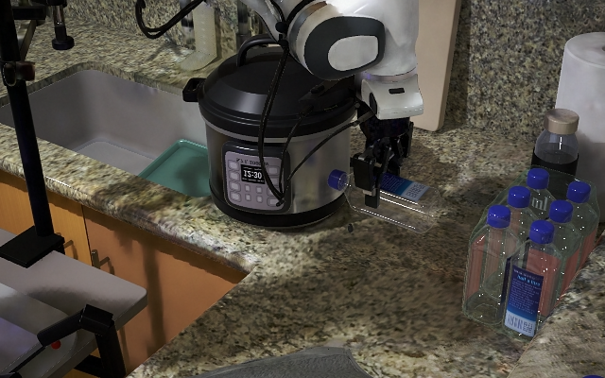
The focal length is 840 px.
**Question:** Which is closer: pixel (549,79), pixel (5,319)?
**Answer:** That's pixel (5,319).

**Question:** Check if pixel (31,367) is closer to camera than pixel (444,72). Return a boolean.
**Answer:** true

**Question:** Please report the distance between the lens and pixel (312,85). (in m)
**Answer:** Somewhere near 1.33 m.

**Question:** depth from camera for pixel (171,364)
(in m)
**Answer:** That's 1.15 m.

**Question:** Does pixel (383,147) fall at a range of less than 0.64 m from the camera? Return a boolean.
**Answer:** false

